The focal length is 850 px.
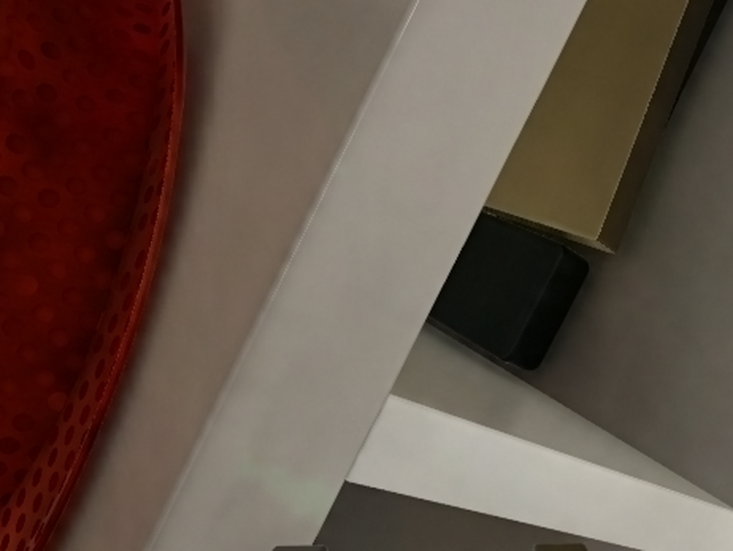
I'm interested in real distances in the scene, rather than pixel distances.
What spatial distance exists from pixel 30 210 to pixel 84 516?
7.2 centimetres

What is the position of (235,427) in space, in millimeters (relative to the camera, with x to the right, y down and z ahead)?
(-24, 29, 160)

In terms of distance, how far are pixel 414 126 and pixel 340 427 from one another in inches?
2.44

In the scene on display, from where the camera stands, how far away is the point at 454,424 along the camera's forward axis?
0.19 metres

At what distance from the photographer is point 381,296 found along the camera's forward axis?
0.17 meters

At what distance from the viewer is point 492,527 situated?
0.36 m

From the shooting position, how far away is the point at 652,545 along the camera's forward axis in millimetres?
250

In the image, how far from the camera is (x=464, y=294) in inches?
15.18

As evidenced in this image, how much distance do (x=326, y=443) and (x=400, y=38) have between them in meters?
0.08

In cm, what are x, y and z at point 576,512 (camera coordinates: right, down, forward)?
(5.8, 6.5, 22.4)

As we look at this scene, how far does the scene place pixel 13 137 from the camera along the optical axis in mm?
205

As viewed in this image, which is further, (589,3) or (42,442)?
(589,3)

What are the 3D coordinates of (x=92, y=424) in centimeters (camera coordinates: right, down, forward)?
(-5.7, 3.2, 18.2)

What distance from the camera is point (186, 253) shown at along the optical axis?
187 mm

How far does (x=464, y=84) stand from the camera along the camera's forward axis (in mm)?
163

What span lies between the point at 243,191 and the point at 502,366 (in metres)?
0.23

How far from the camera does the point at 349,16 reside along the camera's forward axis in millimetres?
168

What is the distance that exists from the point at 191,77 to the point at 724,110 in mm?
227

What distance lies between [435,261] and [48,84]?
0.11m
